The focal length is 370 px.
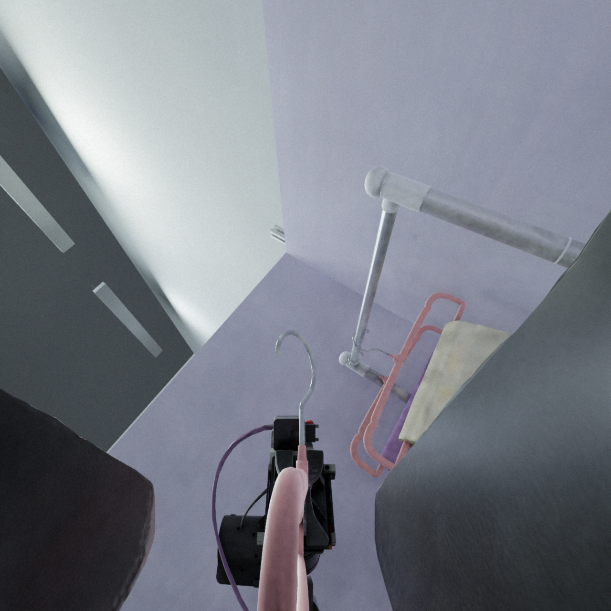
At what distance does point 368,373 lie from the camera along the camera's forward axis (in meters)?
0.775

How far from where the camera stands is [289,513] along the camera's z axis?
6.9 centimetres

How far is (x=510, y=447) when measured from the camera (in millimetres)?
27

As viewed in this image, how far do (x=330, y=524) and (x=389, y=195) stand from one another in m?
0.351

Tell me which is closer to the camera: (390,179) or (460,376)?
(390,179)

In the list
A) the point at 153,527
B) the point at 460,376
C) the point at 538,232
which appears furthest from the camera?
the point at 460,376

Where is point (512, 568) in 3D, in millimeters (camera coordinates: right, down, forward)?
(15, 19, 27)

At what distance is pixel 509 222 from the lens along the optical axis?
13.03 inches

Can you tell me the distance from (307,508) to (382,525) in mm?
303

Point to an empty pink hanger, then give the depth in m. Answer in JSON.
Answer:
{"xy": [285, 498], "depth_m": 0.073}

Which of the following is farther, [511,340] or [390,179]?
[390,179]

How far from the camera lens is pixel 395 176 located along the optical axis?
0.367 m

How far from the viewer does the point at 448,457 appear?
1.47 inches

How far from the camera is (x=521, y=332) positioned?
1.02 inches

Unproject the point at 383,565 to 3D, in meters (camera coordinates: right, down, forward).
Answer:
(0.013, 0.043, 0.062)

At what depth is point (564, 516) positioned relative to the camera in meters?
0.022

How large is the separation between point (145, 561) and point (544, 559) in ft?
0.217
